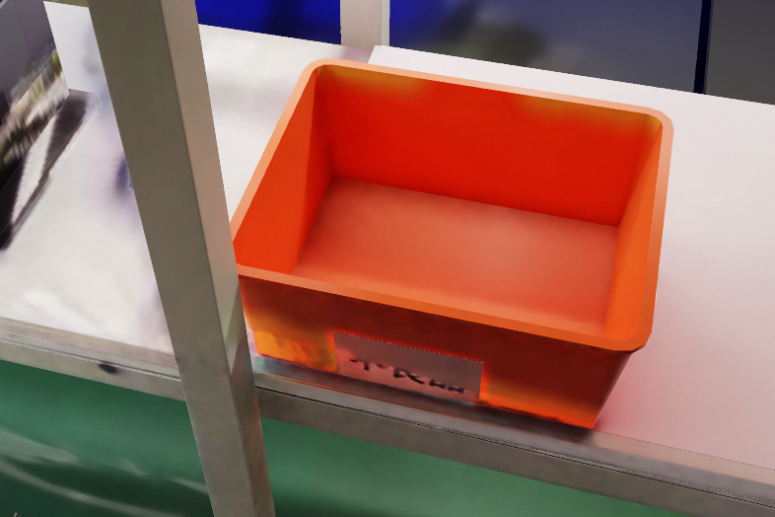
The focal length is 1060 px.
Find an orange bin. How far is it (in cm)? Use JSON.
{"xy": [486, 295], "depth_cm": 82.4}
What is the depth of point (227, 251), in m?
0.663
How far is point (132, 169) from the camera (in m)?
0.590
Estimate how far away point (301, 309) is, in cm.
72.2
